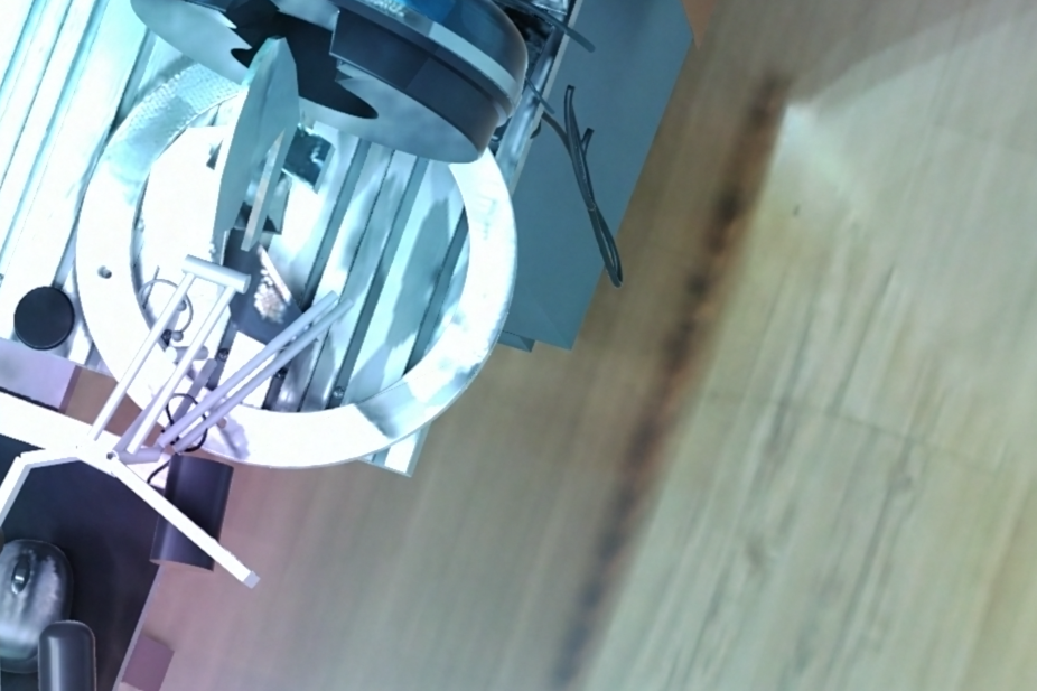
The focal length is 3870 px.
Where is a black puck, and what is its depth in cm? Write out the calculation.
Location: (47, 320)
Endpoints: (44, 285), (44, 350)
Apparent span = 350 − 285 = 65 px
Real span ≈ 4.3 cm
Depth = focal length × real span ÷ apparent span = 3870 × 4.3 ÷ 65 = 256.0 cm
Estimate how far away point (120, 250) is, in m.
2.511
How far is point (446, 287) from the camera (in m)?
2.495
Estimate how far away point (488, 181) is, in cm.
248.6
